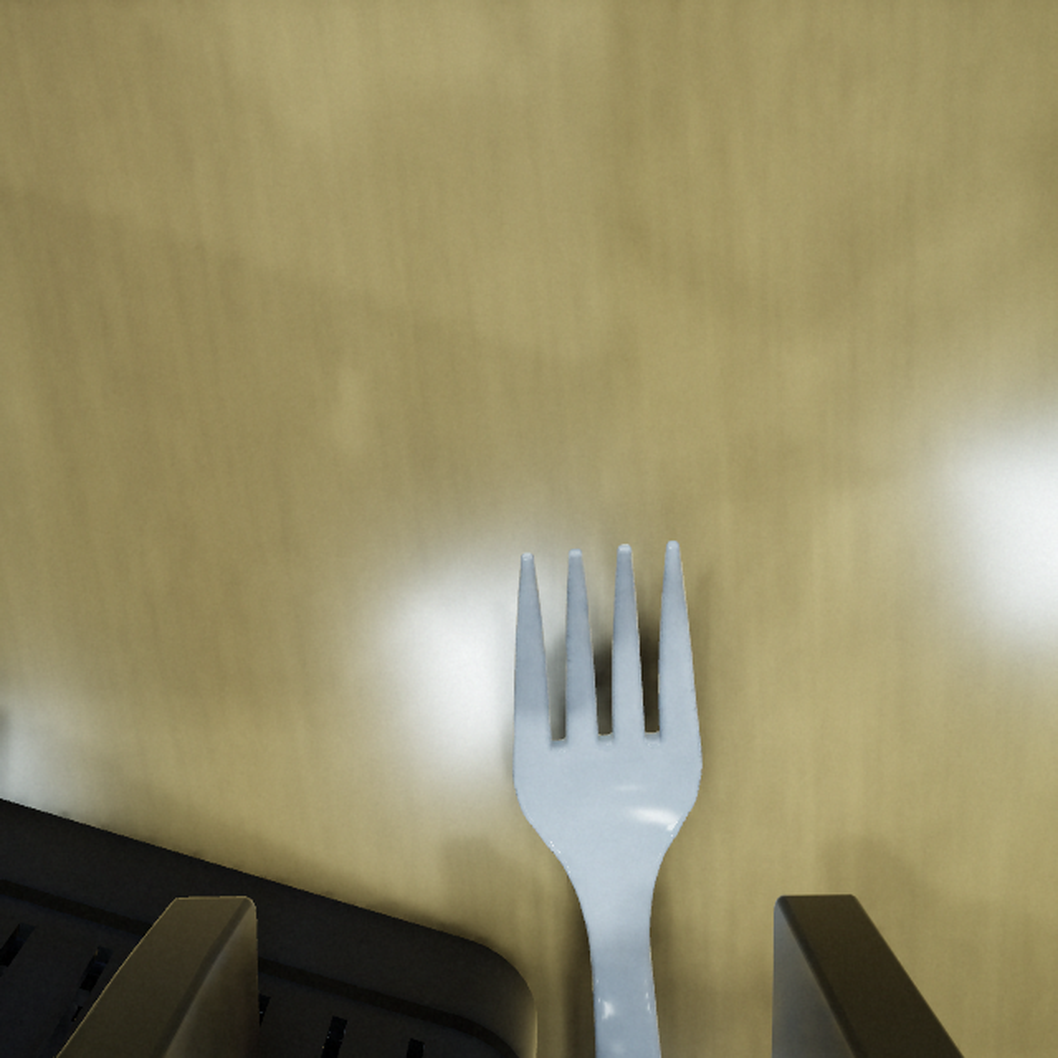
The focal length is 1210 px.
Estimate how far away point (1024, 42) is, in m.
0.138
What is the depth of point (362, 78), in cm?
14.1
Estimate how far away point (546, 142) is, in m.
0.143
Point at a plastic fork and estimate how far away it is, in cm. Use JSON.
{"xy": [599, 834], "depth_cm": 16.6}
